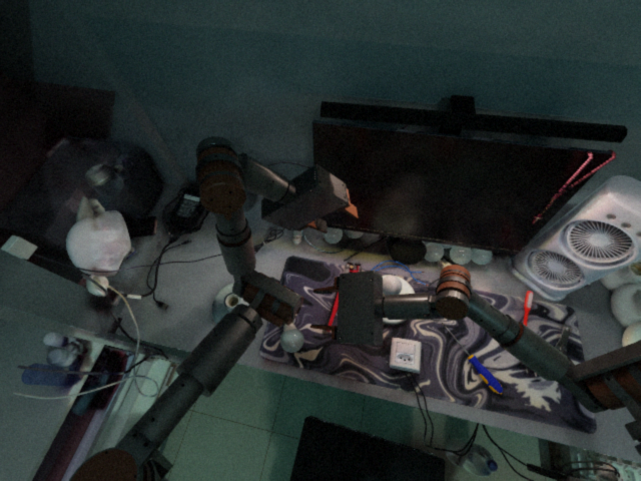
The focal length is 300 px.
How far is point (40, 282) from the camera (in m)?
0.61
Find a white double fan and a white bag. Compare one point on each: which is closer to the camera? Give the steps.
White double fan: pixel (601, 245), depth ≈ 63.7 cm
White bag: pixel (94, 230), depth ≈ 72.3 cm
Depths: 63.7 < 72.3
Closer to the camera: white double fan
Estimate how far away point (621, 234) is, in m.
0.61
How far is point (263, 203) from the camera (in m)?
0.57
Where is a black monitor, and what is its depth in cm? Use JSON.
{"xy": [518, 176], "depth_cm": 59.6}
